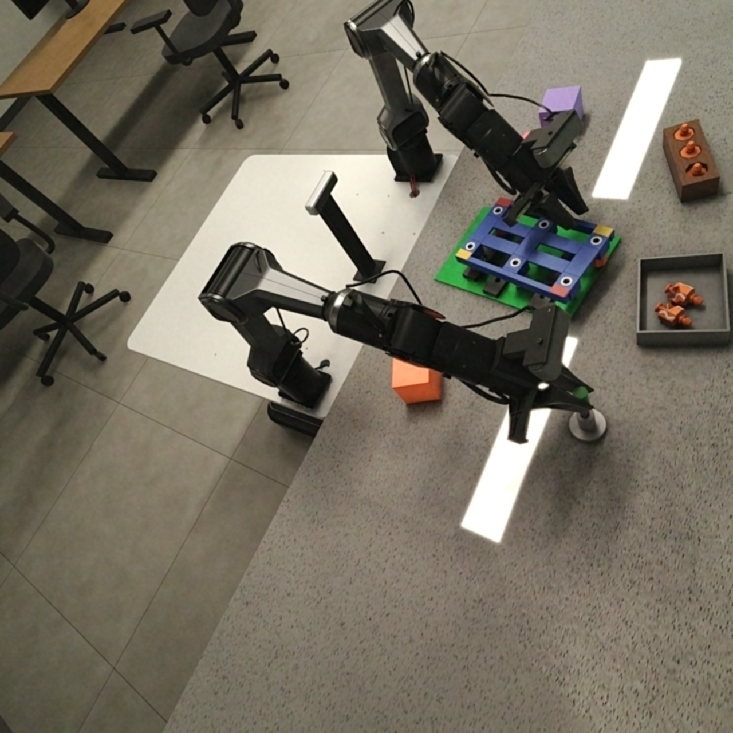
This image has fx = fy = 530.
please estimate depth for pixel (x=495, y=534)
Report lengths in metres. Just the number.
0.696
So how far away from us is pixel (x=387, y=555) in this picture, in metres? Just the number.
0.742
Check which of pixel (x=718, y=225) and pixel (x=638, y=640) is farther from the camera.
pixel (x=718, y=225)
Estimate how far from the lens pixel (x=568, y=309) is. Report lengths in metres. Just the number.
0.798
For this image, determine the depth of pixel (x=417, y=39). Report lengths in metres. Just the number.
0.782
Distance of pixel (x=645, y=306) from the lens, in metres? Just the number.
0.750
